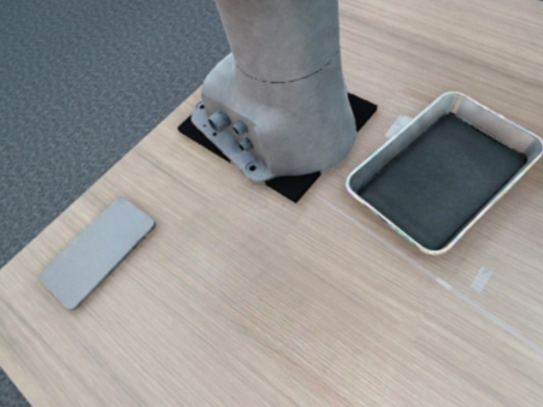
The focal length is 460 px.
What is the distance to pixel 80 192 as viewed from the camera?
61.67 inches

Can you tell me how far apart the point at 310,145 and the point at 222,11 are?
17.7 cm

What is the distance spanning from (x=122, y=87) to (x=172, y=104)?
0.255 m

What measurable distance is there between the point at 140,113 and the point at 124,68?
11.29 inches

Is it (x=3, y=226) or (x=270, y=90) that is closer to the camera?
(x=270, y=90)

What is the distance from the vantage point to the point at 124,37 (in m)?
1.977

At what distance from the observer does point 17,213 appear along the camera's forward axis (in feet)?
5.119

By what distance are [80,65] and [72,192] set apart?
65.7cm

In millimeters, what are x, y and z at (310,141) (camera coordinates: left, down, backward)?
(-43, -69, -508)

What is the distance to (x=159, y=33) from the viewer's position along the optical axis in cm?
195.7

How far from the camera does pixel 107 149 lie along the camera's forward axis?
164.8cm

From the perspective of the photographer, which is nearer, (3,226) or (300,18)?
(300,18)

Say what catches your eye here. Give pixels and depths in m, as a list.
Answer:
- grey rectangular slab [133,226]: 0.545 m
- grey tray [379,160]: 0.527 m

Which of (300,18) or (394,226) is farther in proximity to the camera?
(394,226)

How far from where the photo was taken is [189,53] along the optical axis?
1855 millimetres

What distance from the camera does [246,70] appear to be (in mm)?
445

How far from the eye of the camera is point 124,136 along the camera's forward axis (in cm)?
166.9

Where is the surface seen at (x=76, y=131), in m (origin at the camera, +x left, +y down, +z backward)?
(0.730, -0.269, -1.722)
